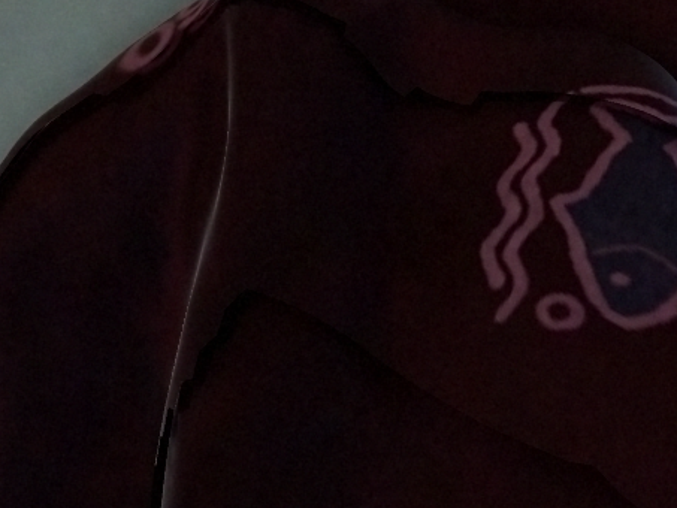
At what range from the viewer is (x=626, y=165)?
7.0 centimetres

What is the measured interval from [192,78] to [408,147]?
0.05 m

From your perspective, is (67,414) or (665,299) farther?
(67,414)

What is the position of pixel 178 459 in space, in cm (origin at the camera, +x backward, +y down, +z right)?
(-7.8, 3.2, -2.4)

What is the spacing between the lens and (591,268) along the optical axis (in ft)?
0.21

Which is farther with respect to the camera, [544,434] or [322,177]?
[322,177]

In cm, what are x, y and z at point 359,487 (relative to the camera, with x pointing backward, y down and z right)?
(-7.1, 3.6, 0.4)

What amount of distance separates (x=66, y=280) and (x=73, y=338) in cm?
1.6

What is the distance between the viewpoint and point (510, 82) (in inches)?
3.32

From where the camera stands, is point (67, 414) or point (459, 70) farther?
point (67, 414)

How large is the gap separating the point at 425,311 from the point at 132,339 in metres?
0.08

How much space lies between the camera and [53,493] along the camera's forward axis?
0.441ft

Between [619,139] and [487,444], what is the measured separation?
60mm

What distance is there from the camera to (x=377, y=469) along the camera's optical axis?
72 mm

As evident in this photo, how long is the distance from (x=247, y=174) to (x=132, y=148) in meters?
0.04

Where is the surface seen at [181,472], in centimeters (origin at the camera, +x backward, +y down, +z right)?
(-7.6, 3.3, -2.3)

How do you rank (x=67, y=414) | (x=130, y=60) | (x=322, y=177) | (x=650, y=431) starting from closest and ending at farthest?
(x=650, y=431)
(x=322, y=177)
(x=130, y=60)
(x=67, y=414)

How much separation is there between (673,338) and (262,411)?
64mm

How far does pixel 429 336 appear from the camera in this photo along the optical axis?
0.07 meters

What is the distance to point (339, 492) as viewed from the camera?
0.07 metres

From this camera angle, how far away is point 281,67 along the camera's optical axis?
0.08 meters

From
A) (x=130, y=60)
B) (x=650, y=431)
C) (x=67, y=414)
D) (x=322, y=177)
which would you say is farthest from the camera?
(x=67, y=414)

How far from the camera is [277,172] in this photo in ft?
0.27
